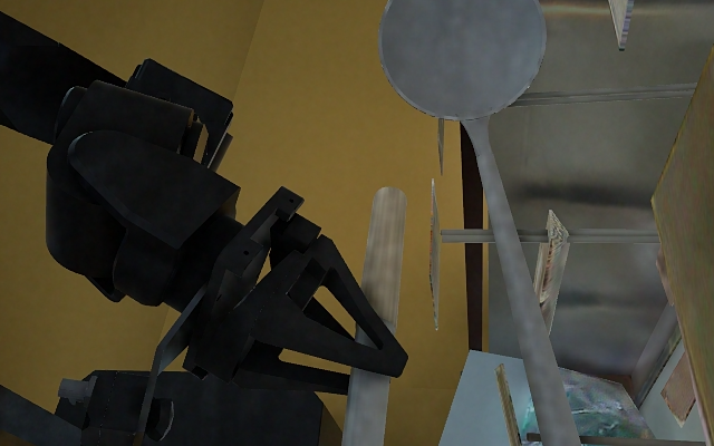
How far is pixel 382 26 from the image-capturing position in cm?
45.8

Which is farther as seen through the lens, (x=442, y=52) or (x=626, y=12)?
(x=442, y=52)

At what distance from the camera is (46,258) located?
6.288 feet

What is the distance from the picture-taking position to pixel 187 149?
1.151 feet

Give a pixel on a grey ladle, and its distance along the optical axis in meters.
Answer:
[479, 48], 0.488 meters

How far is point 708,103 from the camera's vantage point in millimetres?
93

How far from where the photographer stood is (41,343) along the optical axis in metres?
1.725

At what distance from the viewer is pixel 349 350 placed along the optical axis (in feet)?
0.959

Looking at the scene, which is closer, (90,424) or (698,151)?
(698,151)

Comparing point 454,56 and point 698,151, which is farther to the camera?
point 454,56

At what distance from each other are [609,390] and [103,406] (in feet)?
3.184

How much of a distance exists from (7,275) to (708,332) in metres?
2.158

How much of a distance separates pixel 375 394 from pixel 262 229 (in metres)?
0.097

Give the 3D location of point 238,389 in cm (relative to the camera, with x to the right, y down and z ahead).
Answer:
(-25.2, 35.4, 126.6)

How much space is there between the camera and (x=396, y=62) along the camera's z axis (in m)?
0.474

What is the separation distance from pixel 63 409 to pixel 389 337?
4.107 ft

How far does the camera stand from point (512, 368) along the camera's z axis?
1087mm

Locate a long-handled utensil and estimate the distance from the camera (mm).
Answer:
[379, 285], 340 mm

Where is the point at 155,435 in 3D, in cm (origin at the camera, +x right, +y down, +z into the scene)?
(-8.4, 8.9, 25.0)
